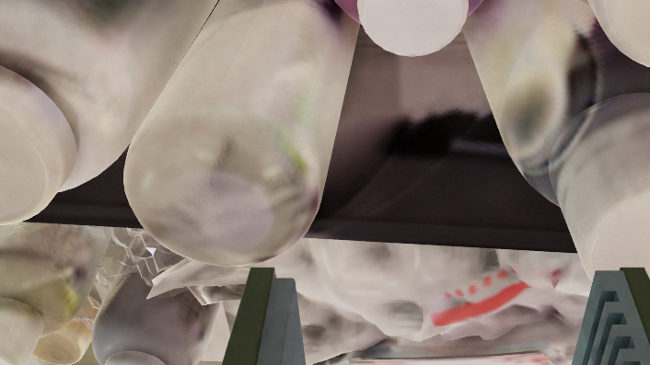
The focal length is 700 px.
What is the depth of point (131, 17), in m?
0.184
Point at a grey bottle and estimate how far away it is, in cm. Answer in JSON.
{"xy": [180, 329], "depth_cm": 34.0}
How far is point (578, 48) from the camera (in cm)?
17.5
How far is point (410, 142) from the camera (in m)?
0.251
